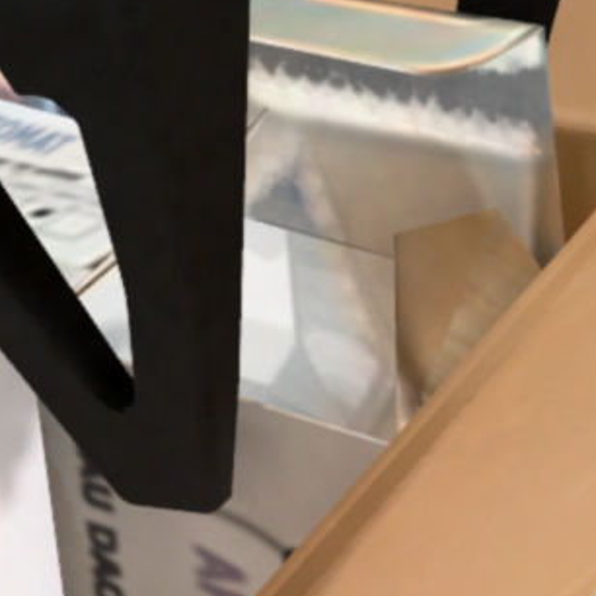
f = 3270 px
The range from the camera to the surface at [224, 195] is 13 inches.
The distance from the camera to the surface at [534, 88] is 15 inches.
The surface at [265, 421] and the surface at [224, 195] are 2 inches apart.
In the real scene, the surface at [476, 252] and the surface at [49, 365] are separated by 2 inches, point to point.
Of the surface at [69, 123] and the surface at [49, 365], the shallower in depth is the surface at [49, 365].
